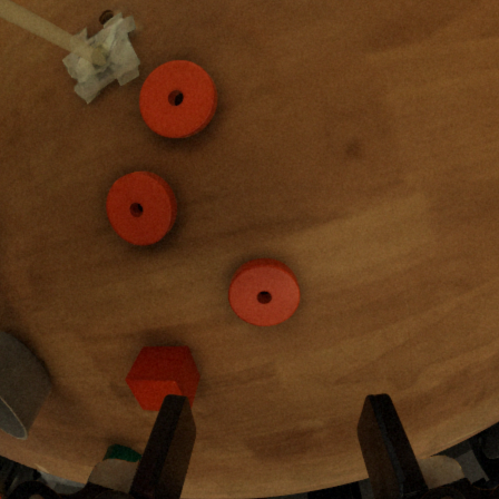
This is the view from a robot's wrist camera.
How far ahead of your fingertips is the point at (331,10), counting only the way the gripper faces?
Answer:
3.0 inches
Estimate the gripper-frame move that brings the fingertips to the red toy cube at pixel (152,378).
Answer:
2.6 inches to the left / 1.5 inches down / 1.8 inches forward
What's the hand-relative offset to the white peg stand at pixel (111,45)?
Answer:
3.3 inches to the left / 5.5 inches up / 2.8 inches forward
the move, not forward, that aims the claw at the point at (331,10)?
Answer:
1.1 inches to the right / 6.0 inches up
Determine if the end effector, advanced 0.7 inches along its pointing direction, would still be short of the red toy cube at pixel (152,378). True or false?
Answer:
true
